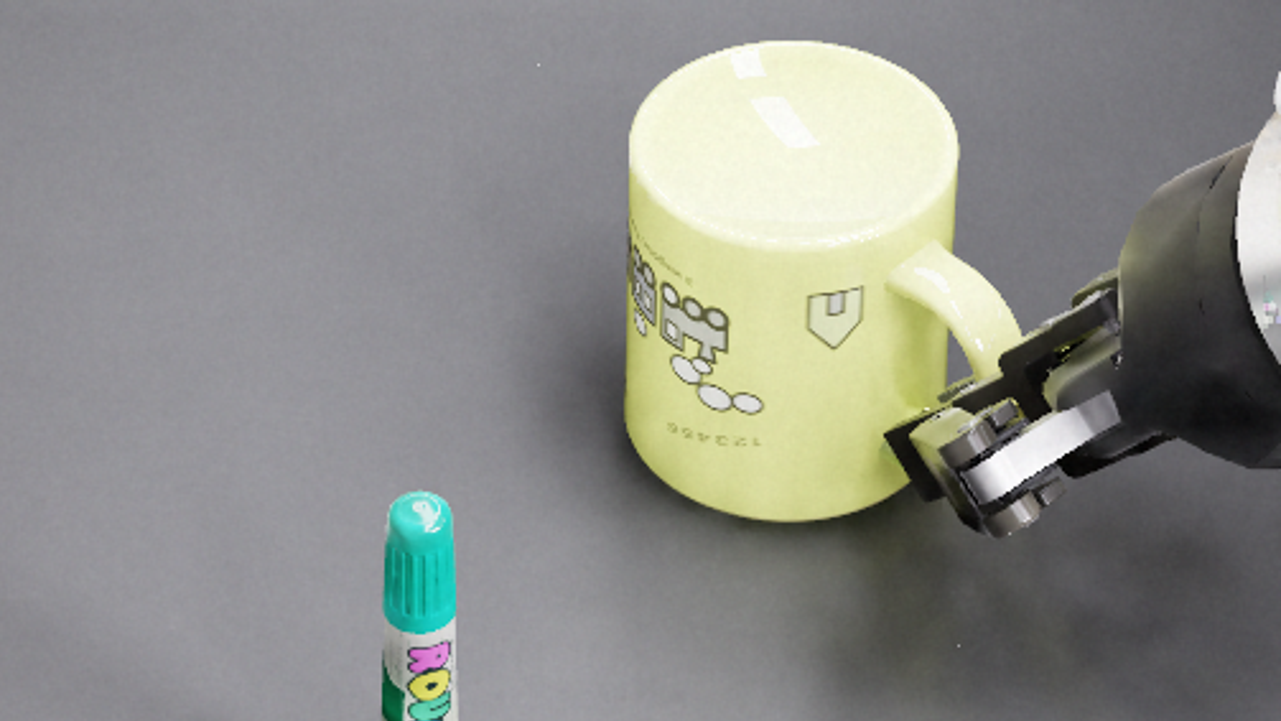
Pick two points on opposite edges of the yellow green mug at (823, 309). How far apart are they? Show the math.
True span ~ 12.4 cm
Opposite edges: (820, 519), (829, 43)
Apparent span = sqrt((829 - 820)**2 + (519 - 43)**2) = 476 px
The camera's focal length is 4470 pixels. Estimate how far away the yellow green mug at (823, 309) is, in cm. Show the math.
Distance from the camera = focal length * true span / apparent span = 4470 * 12.4 / 476 = 116.4 cm
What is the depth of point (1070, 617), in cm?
116.3
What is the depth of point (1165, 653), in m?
1.155
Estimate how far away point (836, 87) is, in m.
1.162
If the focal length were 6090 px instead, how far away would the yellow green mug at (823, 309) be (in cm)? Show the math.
Distance from the camera = focal length * true span / apparent span = 6090 * 12.4 / 476 = 158.6 cm
